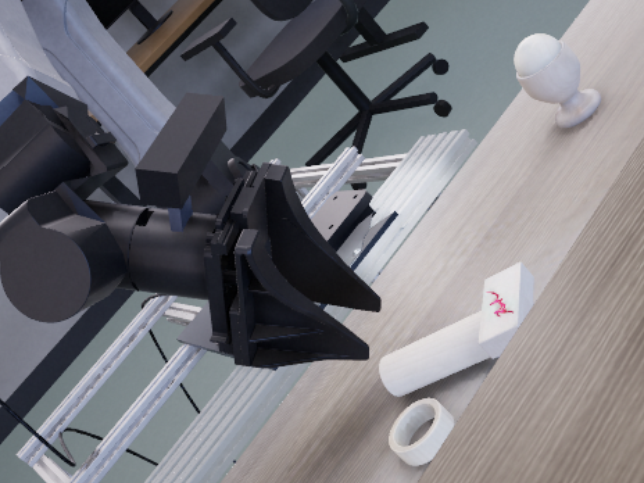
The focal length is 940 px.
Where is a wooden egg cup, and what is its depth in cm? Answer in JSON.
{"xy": [582, 103], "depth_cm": 77.7}
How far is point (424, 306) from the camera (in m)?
0.73
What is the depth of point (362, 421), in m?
0.68
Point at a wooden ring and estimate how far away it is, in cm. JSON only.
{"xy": [399, 429], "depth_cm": 61.4}
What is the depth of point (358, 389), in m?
0.71
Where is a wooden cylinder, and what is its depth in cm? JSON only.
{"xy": [454, 356], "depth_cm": 61.7}
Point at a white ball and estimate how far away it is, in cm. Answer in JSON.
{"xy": [544, 49], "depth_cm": 75.1}
